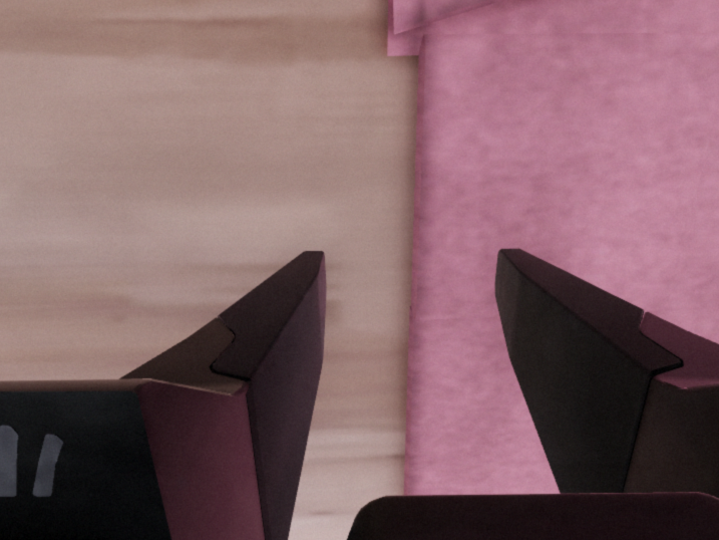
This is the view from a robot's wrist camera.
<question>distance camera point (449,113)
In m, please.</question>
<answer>~0.128 metres</answer>
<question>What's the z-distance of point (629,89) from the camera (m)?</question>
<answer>~0.128 metres</answer>
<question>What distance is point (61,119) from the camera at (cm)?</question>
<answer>~12.9 centimetres</answer>
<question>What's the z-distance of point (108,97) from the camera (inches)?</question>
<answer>~5.0 inches</answer>
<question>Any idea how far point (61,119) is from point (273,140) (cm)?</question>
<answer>~4.9 centimetres</answer>
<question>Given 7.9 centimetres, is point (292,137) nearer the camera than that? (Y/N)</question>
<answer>N</answer>
